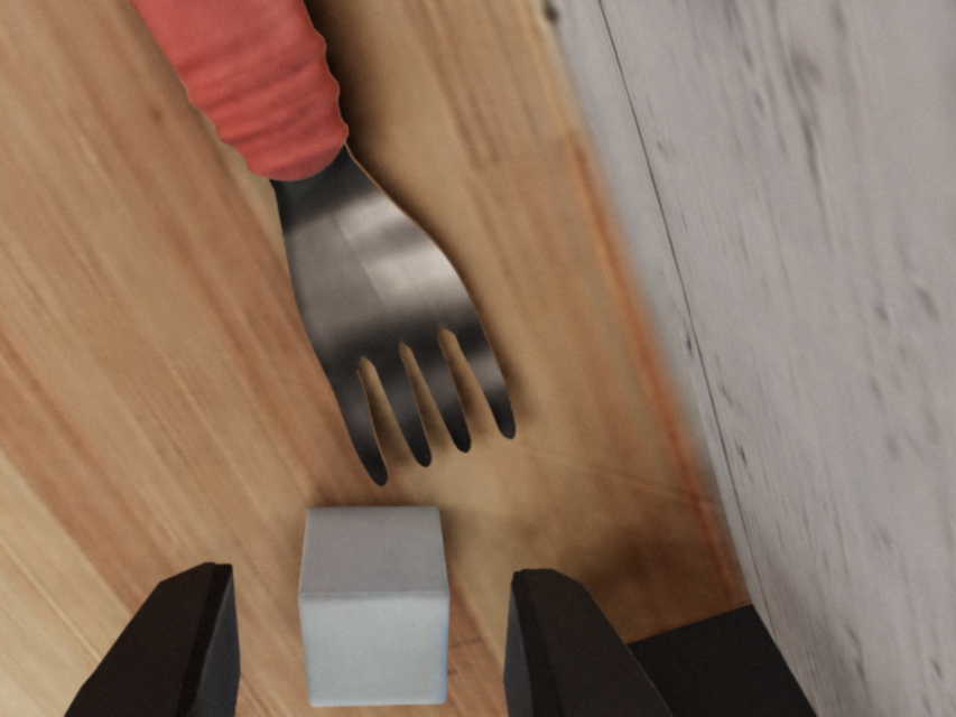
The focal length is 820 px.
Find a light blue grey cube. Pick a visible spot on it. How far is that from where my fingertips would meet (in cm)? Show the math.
Where the fingertips would meet: pixel (371, 616), depth ≈ 14.1 cm
Light blue grey cube: pixel (360, 654), depth ≈ 13.2 cm
Ahead = object depth - fingertip depth = 13.2 - 14.1 = -0.9 cm
Right of the fingertips ≈ -0.2 cm
Down from the fingertips ≈ 0.3 cm
Total distance = √(ahead² + right² + down²) = √((-0.9)² + (-0.2)² + 0.3²) = 1.0 cm
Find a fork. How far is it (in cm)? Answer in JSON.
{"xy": [224, 58], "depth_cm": 10.0}
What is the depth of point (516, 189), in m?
0.123
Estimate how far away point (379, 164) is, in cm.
12.1
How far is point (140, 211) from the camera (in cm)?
12.4
